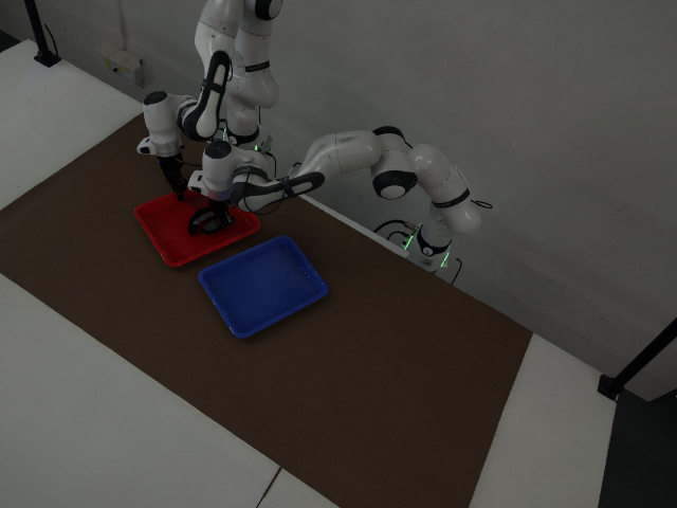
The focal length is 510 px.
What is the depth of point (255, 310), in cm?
153.8
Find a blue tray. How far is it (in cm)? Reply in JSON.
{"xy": [262, 296], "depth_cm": 157.0}
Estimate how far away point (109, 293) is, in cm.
147.8
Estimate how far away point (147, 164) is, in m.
1.779
